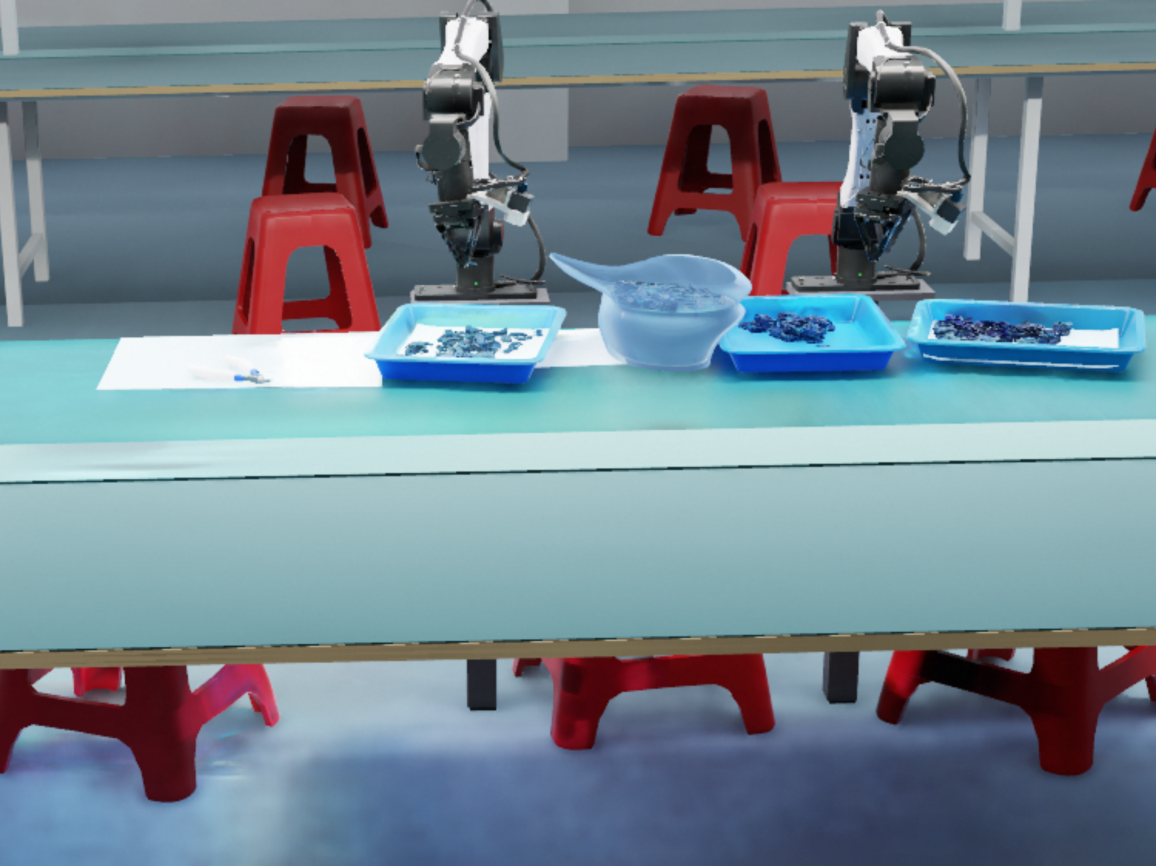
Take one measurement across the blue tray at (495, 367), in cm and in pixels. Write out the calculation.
True size ≈ 26.4 cm
Opposite edges: (371, 340), (551, 344)
Size in pixels = sqrt((551 - 371)^2 + (344 - 340)^2) = 180 px
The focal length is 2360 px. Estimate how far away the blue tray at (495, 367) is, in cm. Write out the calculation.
Depth = focal length * true size / size in pixels = 2360 * 26.4 / 180 = 346.1 cm
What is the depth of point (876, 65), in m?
3.351
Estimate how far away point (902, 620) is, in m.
2.484
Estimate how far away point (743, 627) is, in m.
2.475
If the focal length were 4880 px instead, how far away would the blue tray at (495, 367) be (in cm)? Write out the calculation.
Depth = focal length * true size / size in pixels = 4880 * 26.4 / 180 = 715.7 cm
